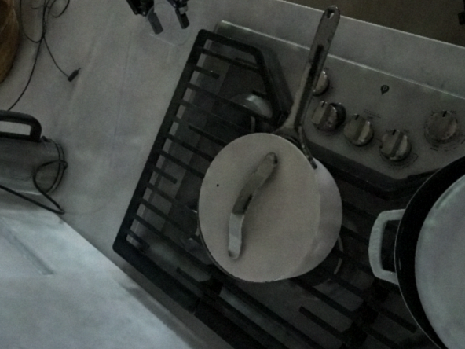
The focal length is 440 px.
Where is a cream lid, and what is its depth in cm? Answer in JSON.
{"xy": [265, 189], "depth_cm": 58.7}
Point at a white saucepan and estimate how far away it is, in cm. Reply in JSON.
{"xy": [327, 222], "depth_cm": 58.4}
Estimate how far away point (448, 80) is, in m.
0.64
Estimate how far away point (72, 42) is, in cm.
112.3
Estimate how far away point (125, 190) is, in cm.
97.1
